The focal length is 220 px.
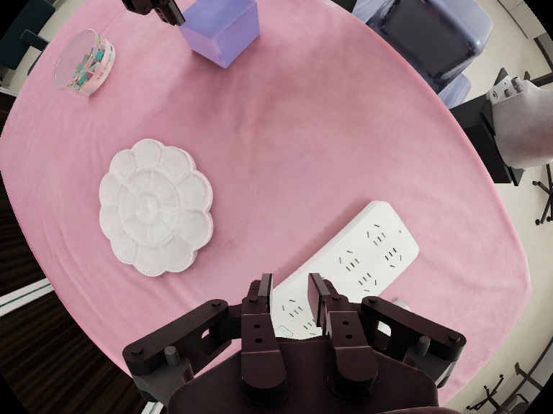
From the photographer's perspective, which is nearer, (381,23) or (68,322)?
(381,23)

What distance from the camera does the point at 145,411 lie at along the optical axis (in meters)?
0.434

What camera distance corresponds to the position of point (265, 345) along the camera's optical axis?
6.4 centimetres

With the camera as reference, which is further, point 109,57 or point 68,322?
point 68,322

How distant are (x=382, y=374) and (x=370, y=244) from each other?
0.631 ft

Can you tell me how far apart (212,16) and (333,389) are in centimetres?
30.3

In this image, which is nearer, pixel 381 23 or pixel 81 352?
pixel 381 23

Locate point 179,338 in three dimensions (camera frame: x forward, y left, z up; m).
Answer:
(0.069, 0.037, -0.051)

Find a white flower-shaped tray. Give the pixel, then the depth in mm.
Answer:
[147, 210], 246 mm

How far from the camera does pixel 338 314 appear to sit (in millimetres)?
82

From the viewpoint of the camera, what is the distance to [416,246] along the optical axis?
22.9cm

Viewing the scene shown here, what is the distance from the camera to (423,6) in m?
0.230

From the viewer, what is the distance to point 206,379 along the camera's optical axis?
2.03 inches

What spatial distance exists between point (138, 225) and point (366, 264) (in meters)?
0.283

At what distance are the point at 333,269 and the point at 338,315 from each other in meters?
0.156

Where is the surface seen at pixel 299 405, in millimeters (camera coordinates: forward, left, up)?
(43, -6, -54)

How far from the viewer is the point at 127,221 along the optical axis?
247 millimetres

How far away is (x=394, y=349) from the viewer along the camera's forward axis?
0.252 ft

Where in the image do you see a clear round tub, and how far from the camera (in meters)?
(99, 73), 0.220 meters
